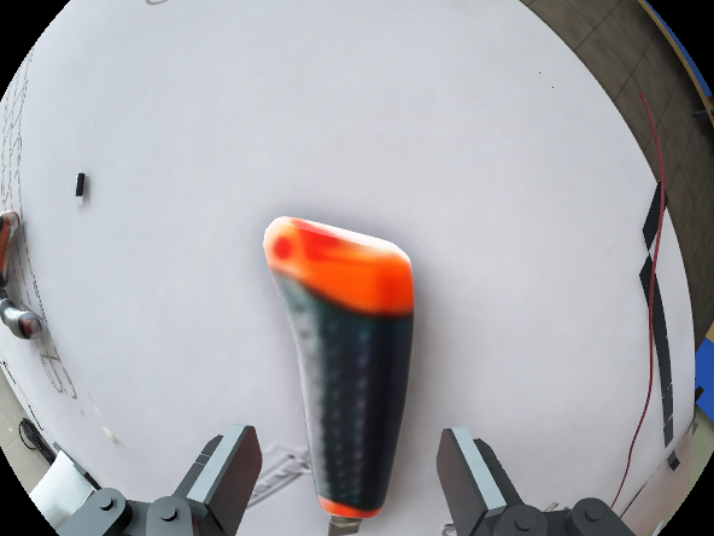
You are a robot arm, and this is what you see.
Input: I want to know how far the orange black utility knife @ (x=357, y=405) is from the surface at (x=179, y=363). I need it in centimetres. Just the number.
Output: 8.9
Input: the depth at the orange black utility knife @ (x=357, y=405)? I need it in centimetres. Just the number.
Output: 8.1
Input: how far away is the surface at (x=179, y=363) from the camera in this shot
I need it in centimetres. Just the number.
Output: 10.6
